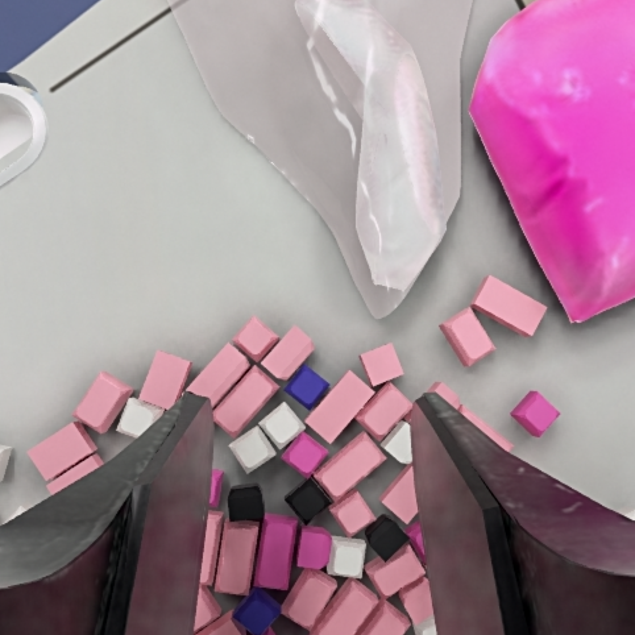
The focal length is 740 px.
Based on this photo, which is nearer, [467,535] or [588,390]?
[467,535]

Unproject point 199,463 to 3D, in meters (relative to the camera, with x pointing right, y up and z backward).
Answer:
(-0.021, -0.027, -0.135)

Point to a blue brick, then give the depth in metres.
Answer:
(302, 384), 0.178 metres

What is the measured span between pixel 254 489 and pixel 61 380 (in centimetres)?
5.5

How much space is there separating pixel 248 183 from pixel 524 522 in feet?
0.415

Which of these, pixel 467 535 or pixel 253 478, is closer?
pixel 467 535

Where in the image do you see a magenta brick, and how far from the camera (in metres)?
[276, 552], 0.175 metres

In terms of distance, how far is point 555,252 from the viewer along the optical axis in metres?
0.175

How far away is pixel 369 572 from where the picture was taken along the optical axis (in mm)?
176

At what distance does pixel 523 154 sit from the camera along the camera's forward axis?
0.570 ft

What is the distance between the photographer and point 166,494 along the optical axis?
105 millimetres

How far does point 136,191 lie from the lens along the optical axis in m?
0.188

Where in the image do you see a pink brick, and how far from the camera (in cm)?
(347,509), 17.6 cm

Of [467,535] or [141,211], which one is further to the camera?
[141,211]

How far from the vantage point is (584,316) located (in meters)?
0.177

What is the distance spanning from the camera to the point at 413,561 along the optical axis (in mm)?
176

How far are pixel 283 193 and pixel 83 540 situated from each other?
12.3cm

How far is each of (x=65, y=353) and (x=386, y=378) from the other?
0.258 feet

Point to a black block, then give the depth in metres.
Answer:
[301, 496], 0.176 metres

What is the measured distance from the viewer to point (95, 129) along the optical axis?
189 millimetres

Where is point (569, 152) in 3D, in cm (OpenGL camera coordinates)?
(5.8, 3.8, -17.0)
